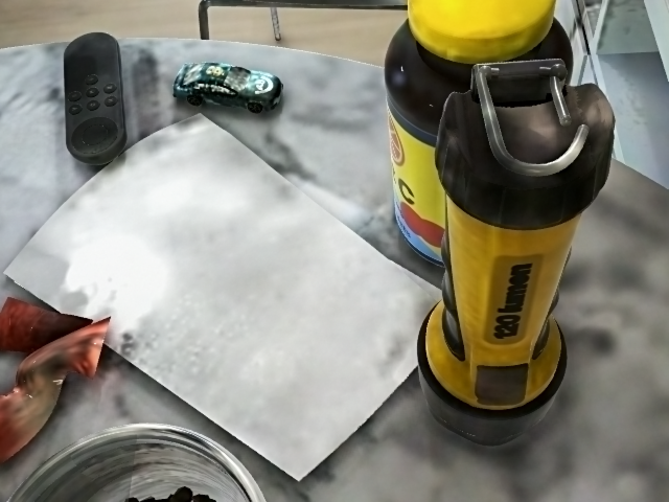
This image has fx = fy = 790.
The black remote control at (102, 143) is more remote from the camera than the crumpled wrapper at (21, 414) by 82 millimetres.
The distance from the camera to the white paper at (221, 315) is 423 millimetres.
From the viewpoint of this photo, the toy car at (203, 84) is 500 millimetres away.
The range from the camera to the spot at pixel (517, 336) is 301 millimetres.
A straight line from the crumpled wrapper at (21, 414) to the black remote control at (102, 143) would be 171 millimetres long.
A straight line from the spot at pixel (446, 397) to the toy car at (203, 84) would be 266 millimetres long.
